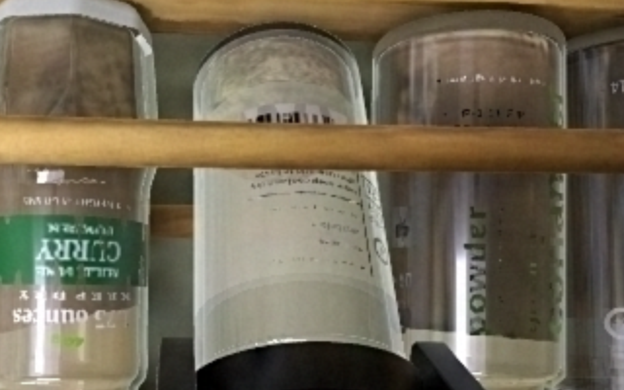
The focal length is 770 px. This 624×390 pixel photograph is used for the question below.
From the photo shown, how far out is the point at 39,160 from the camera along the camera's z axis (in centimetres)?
14.7

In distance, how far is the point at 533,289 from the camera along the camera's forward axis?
18.5cm

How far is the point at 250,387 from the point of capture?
141 millimetres

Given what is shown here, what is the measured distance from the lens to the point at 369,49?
0.253 metres

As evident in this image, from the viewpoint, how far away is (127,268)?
0.172 meters

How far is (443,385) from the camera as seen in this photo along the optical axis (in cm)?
15.0

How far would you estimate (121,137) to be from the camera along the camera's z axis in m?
0.149

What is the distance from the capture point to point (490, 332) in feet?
0.593

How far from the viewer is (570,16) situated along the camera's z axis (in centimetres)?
20.6
